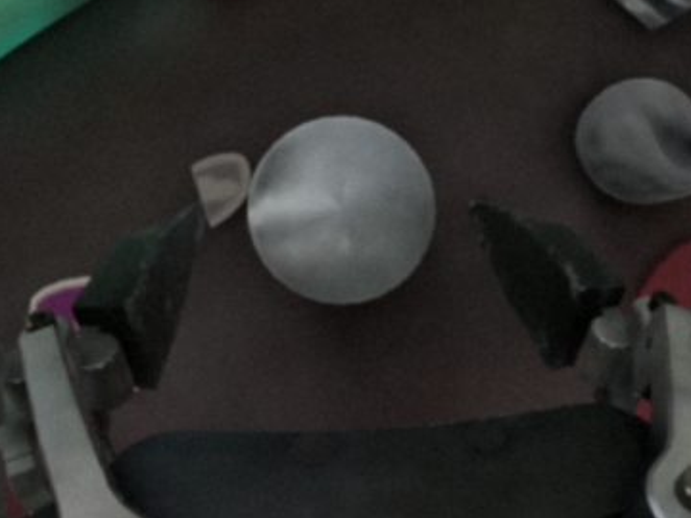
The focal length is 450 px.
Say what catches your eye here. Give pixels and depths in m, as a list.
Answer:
- grey ball (334, 181): 0.110 m
- small grey container (640, 125): 0.123 m

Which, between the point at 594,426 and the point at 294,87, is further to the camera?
the point at 294,87

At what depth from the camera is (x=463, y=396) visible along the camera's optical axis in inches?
6.83

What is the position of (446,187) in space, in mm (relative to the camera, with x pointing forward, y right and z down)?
(165, 38, -26)

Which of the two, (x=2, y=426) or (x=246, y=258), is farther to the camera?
(x=246, y=258)

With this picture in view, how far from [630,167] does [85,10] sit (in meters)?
0.227

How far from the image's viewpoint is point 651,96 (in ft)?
0.432

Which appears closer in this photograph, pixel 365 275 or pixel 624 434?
pixel 624 434

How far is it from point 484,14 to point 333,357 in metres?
0.148

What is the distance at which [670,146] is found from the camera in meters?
0.131

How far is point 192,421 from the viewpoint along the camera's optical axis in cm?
17.4

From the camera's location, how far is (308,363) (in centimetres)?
17.1

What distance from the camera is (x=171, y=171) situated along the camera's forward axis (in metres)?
0.163

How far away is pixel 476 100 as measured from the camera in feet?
0.530

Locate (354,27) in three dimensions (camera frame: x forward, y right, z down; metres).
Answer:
(0.158, 0.005, -0.088)

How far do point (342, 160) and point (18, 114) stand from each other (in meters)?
0.159

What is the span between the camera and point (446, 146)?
16.3 cm

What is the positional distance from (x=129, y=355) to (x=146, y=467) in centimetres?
4.0
